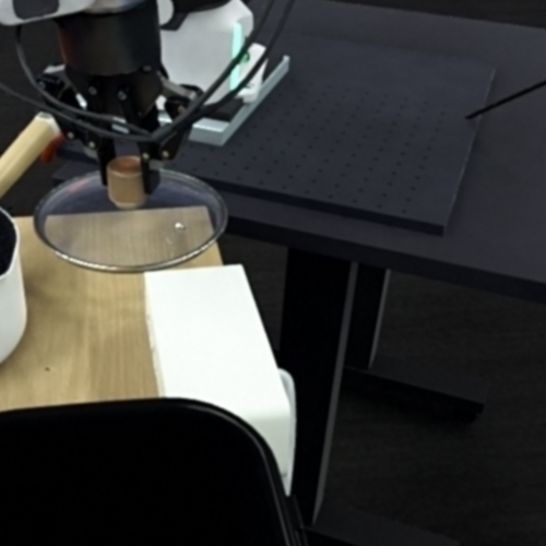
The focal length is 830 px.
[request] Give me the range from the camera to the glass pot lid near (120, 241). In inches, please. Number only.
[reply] 26.6
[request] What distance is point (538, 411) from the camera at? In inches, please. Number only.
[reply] 66.2
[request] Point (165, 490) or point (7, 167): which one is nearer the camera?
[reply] point (165, 490)
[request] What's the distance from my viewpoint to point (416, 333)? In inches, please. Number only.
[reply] 73.2
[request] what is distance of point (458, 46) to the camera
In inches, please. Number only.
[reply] 49.0
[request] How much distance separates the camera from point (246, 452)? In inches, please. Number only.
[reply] 11.4
